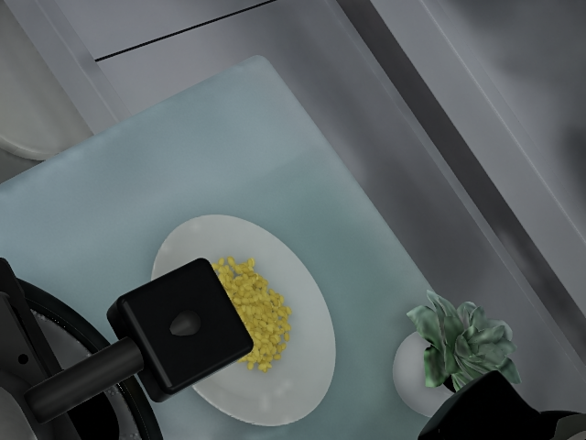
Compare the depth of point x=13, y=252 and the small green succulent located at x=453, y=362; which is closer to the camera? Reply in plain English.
Checking point x=13, y=252 against the small green succulent located at x=453, y=362, the one with less depth is point x=13, y=252.

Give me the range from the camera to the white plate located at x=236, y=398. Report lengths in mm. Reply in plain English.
In this image, the depth of the white plate located at x=236, y=398 is roughly 728 millimeters.

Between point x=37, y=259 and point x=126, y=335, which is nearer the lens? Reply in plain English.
From the camera's viewpoint, the closer of point x=126, y=335 and point x=37, y=259 is point x=126, y=335.

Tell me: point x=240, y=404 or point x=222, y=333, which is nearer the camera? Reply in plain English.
Depth-wise, of point x=240, y=404 and point x=222, y=333, the nearer is point x=222, y=333.

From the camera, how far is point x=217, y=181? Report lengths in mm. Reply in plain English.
The estimated depth of point x=217, y=181 from the camera is 823 millimeters.

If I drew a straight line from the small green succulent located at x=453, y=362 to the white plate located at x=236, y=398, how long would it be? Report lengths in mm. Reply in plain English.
The Euclidean distance from the small green succulent located at x=453, y=362 to the white plate located at x=236, y=398 measures 168 millimeters.

